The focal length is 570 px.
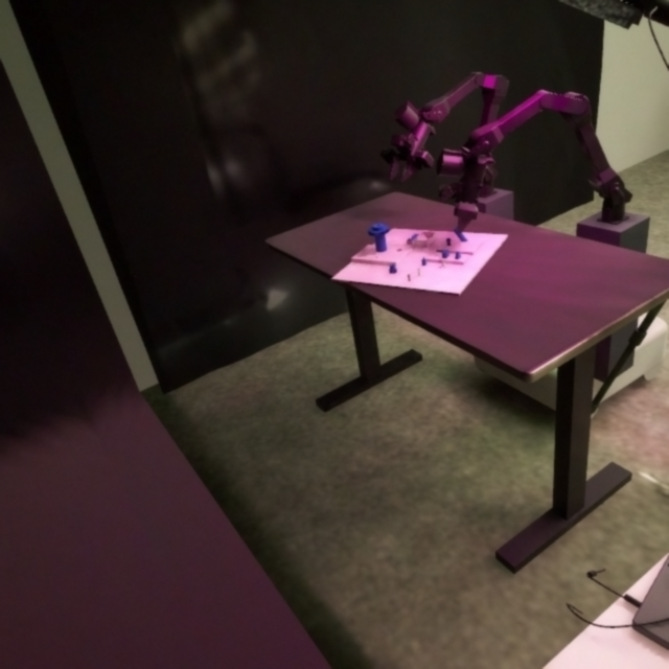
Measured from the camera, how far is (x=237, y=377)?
2.687 meters

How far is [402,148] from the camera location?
181.7 cm

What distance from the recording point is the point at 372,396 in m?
2.385

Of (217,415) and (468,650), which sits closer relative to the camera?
(468,650)

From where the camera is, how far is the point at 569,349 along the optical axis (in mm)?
1147

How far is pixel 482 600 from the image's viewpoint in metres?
1.525

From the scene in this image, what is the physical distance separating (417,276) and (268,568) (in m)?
0.988

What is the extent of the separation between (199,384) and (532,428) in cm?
150.8

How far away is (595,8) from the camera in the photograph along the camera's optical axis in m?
1.201

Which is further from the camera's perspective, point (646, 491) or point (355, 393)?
point (355, 393)

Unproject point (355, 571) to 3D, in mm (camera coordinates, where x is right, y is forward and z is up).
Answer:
(63, 1669, -697)

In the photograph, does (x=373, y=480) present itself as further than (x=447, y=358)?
No

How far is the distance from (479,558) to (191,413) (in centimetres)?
138.9

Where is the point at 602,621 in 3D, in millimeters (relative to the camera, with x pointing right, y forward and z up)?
(413, 874, -442)

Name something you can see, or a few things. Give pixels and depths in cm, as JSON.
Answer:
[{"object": "task board", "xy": [479, 251], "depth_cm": 161.0}]

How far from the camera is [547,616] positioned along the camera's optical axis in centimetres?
145.9

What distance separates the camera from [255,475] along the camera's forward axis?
82.39 inches

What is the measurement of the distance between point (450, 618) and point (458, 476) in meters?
0.516
